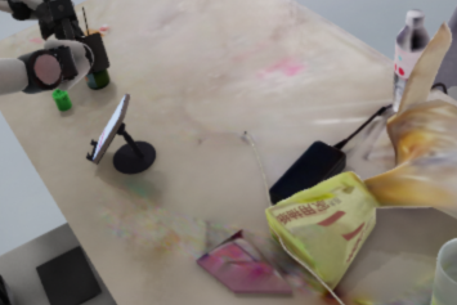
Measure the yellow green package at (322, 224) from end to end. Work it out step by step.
Physical size ~ 18.4 cm
Edges: (292, 257), (362, 182)
Size in pixels = sqrt((362 - 292)**2 + (257 - 182)**2) = 103 px
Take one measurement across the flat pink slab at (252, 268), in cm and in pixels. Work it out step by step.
Physical size ~ 8.8 cm
Edges: (229, 288), (266, 258)
Size in pixels = sqrt((266 - 229)**2 + (288 - 258)**2) = 48 px
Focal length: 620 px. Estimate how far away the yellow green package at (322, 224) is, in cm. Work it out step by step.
Depth = focal length * physical size / size in pixels = 620 * 18.4 / 103 = 110.8 cm
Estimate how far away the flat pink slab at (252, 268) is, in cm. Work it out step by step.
Depth = focal length * physical size / size in pixels = 620 * 8.8 / 48 = 113.7 cm
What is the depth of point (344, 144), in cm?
125.2
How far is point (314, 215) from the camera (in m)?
1.08
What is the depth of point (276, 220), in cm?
108.9
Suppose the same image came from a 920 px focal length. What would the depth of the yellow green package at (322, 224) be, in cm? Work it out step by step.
Depth = focal length * physical size / size in pixels = 920 * 18.4 / 103 = 164.3 cm
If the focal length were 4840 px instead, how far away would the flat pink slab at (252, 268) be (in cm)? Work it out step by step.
Depth = focal length * physical size / size in pixels = 4840 * 8.8 / 48 = 887.3 cm
